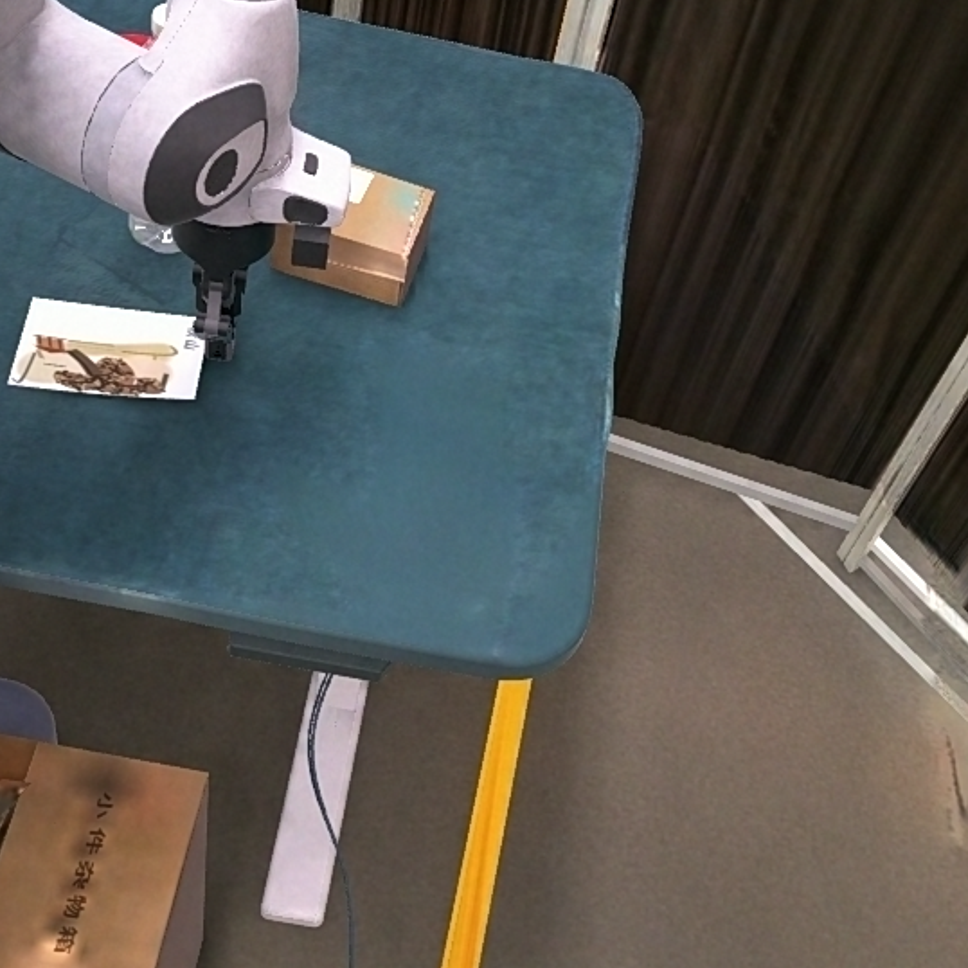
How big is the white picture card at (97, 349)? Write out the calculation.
Physical span ≈ 14.1 cm
Edge pixels: (19, 340), (201, 363)
Span in the image = √((201 − 19)² + (363 − 340)²) = 183 px
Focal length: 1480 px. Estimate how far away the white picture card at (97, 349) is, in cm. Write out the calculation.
Depth = focal length × physical span ÷ span in the image = 1480 × 14.1 ÷ 183 = 114.0 cm
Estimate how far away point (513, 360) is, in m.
1.236
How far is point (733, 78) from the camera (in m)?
1.593
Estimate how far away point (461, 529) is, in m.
1.118
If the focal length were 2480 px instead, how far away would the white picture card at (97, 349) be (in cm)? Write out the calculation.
Depth = focal length × physical span ÷ span in the image = 2480 × 14.1 ÷ 183 = 191.1 cm
